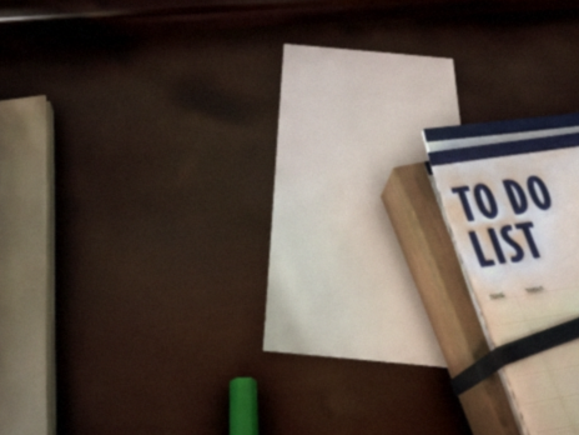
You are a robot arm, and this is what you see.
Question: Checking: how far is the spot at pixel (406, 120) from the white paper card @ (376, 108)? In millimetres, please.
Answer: 12mm.

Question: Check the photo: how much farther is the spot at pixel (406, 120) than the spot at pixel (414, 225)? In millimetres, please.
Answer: 41mm.

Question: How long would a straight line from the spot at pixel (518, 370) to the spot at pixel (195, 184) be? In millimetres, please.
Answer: 117mm.

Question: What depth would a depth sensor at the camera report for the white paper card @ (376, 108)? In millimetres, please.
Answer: 226mm.

